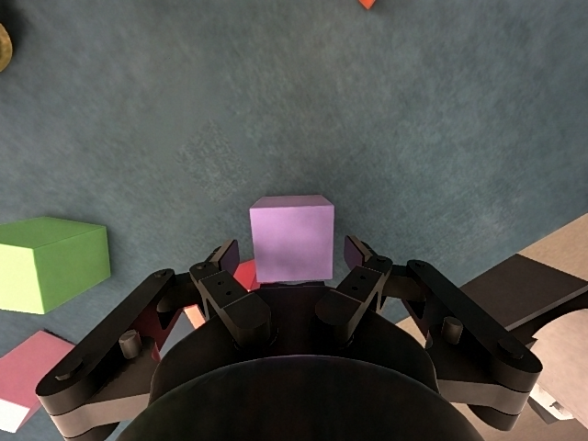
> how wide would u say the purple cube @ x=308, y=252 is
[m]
0.069 metres
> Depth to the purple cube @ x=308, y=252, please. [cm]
16.3 centimetres
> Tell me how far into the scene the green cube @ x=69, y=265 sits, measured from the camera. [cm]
19.2 centimetres
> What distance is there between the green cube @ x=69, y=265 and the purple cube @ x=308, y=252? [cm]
24.6 centimetres
